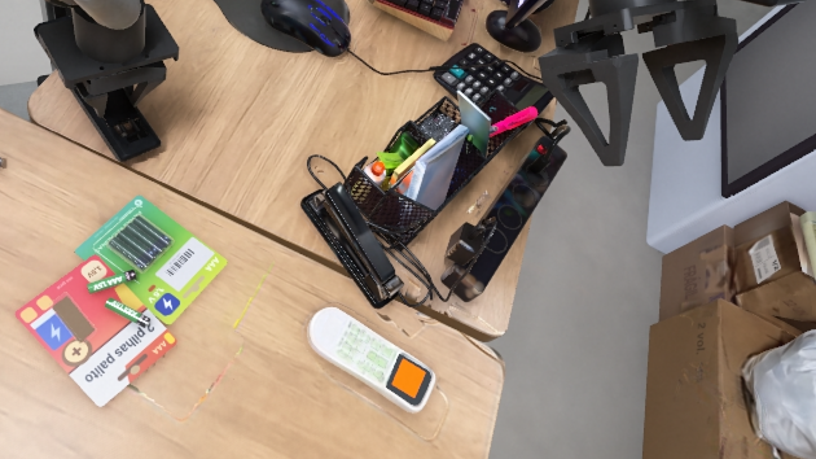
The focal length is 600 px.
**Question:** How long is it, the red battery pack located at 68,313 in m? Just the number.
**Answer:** 0.121

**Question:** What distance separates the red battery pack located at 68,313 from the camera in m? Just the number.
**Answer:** 0.556

